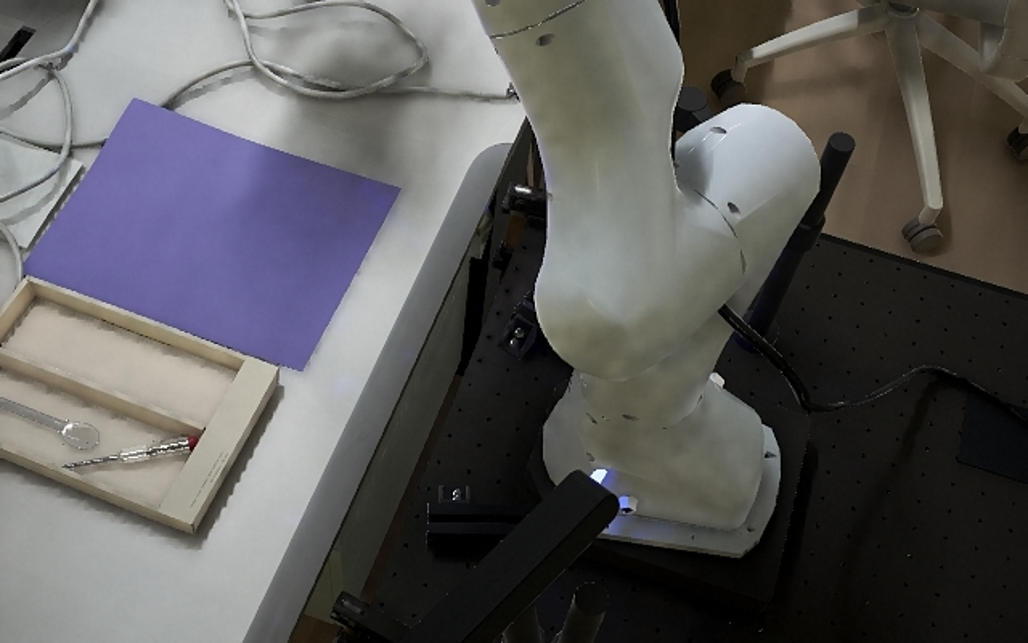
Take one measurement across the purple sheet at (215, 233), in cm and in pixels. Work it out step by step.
Physical size ≈ 32.2 cm
Edge pixels: (78, 185), (351, 280)
Size in the image = √((351 − 78)² + (280 − 185)²) = 289 px
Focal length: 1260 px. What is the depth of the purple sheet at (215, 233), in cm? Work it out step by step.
Depth = focal length × physical size / size in the image = 1260 × 32.2 / 289 = 140.4 cm
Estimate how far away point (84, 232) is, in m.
1.349
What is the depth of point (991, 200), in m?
2.456
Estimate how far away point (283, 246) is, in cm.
136.1
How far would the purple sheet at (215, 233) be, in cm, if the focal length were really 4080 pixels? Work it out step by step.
Depth = focal length × physical size / size in the image = 4080 × 32.2 / 289 = 454.6 cm
